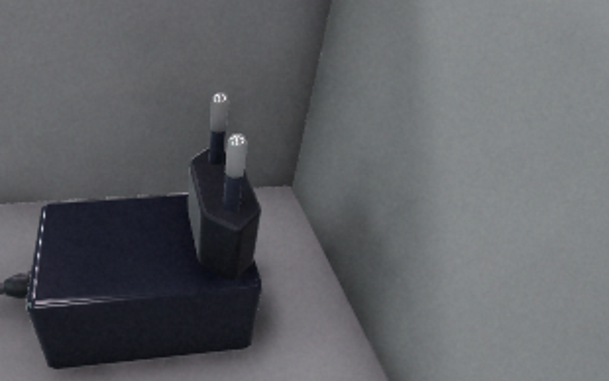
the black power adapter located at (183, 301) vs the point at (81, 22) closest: The black power adapter located at (183, 301).
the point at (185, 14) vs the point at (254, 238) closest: The point at (254, 238).
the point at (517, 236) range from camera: 8 cm.
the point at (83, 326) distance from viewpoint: 9 cm.
